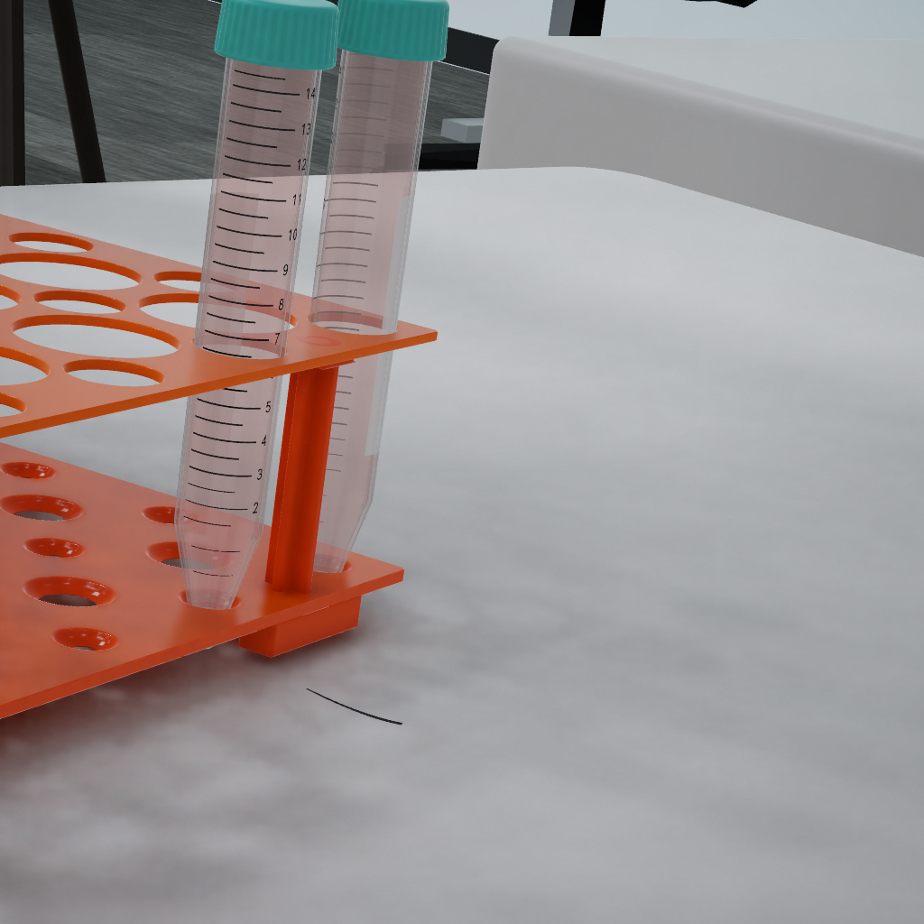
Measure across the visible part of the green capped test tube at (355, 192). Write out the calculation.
Real size: about 1.7 cm
Edge pixels: (324, 188), (414, 200)
Size in the image = sqrt((414 - 324)^2 + (200 - 188)^2) = 91 px
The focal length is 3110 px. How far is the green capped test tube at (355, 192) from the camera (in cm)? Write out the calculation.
Depth = focal length * real size / size in the image = 3110 * 1.7 / 91 = 58.1 cm
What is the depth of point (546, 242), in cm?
100.7
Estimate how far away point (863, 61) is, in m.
2.029
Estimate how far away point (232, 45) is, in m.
0.532
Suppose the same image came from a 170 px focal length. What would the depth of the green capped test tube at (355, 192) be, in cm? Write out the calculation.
Depth = focal length * real size / size in the image = 170 * 1.7 / 91 = 3.2 cm
